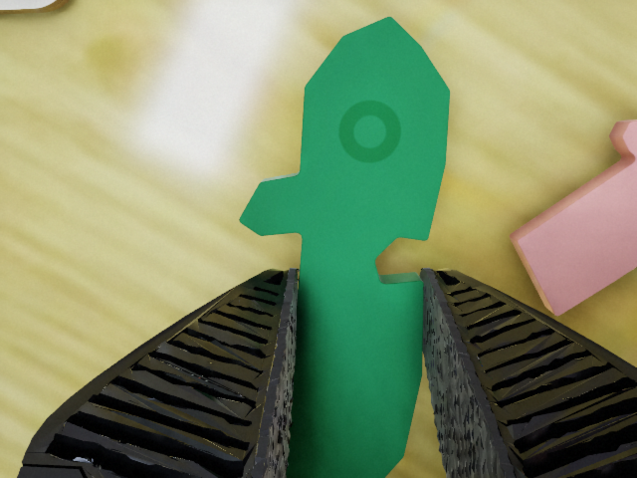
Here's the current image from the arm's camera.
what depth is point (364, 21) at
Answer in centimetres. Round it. approximately 16 centimetres
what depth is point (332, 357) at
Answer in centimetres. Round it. approximately 12 centimetres
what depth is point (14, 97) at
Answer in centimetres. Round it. approximately 16 centimetres
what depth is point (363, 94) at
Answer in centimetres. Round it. approximately 11 centimetres
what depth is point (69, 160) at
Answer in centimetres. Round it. approximately 16 centimetres
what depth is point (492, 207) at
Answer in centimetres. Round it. approximately 16 centimetres
